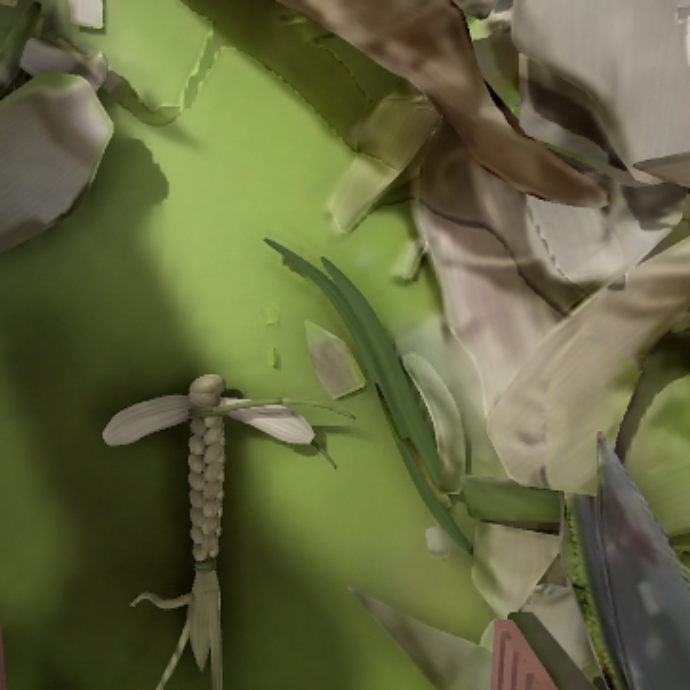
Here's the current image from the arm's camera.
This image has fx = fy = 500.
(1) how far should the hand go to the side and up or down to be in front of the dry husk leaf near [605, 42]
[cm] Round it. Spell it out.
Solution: right nine centimetres; up twelve centimetres
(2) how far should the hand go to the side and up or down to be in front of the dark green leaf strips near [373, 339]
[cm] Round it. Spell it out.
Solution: right three centimetres; up five centimetres
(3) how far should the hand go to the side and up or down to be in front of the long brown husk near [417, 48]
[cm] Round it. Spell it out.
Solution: right four centimetres; up twelve centimetres
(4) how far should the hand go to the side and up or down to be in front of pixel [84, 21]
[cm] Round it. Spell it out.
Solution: left six centimetres; up fifteen centimetres
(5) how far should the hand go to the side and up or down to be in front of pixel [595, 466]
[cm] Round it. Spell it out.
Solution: right nine centimetres; up one centimetre
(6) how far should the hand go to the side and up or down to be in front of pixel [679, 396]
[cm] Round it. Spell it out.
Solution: right twelve centimetres; up three centimetres
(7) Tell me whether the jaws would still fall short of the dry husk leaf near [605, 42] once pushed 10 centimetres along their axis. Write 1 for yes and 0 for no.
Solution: 0
